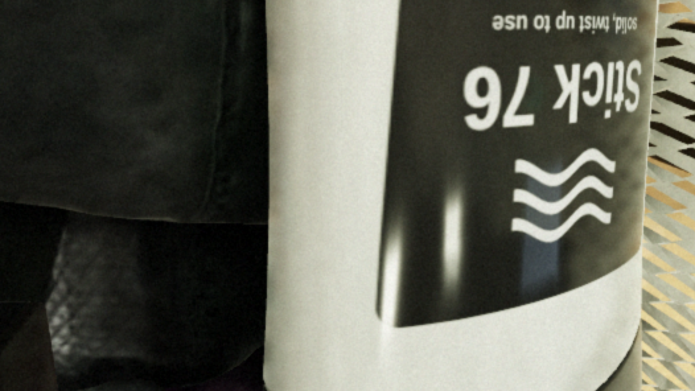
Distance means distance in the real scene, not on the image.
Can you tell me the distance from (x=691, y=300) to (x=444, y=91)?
63 millimetres

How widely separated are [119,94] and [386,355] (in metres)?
0.040

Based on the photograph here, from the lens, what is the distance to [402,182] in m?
0.063

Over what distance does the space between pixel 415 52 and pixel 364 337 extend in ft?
0.096

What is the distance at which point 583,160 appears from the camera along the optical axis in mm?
73

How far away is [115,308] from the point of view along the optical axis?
10.1 centimetres

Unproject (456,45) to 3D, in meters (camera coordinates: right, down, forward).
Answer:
(0.011, -0.015, 0.061)

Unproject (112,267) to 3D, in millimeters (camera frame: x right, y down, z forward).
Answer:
(-38, 12, 100)

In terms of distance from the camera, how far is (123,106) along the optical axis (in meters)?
0.068

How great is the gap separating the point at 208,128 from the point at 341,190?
0.075 feet

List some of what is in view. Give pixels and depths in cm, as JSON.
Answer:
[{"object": "white container", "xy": [484, 260], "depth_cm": 6.8}]

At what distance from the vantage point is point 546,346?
0.075m

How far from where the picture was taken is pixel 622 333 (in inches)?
3.46

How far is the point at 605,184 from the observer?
0.077 metres

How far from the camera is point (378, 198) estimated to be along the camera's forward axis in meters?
0.063
